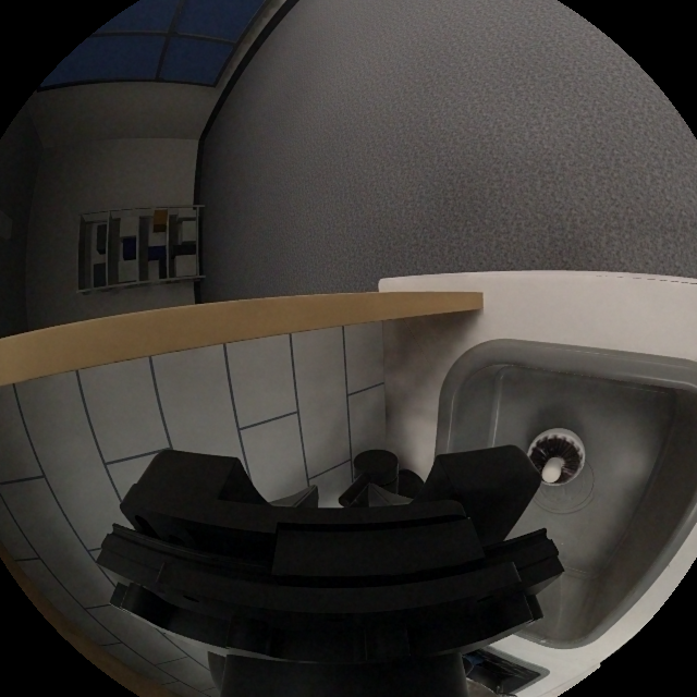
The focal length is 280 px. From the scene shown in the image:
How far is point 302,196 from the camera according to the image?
1.346m

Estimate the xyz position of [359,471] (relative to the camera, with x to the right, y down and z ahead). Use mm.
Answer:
(7, 74, 158)

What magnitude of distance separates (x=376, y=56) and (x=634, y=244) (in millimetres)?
1273

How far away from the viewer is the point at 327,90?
104.3cm

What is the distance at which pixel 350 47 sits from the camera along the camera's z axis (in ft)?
2.779

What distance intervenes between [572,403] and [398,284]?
15.2 centimetres

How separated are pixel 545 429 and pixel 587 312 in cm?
11.4

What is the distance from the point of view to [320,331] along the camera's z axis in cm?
16.3

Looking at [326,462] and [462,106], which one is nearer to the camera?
[326,462]

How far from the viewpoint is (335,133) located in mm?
1064

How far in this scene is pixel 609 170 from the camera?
36.7 cm

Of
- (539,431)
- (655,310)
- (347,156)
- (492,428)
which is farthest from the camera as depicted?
(347,156)

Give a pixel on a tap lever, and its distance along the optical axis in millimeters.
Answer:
(379, 472), 154 millimeters

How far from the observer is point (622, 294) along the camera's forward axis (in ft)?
0.260

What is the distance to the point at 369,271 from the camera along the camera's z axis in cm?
107.2

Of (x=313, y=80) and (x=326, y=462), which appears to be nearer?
(x=326, y=462)

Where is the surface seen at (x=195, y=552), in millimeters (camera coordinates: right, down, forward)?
(-25, 33, 32)

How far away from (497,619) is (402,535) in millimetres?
23
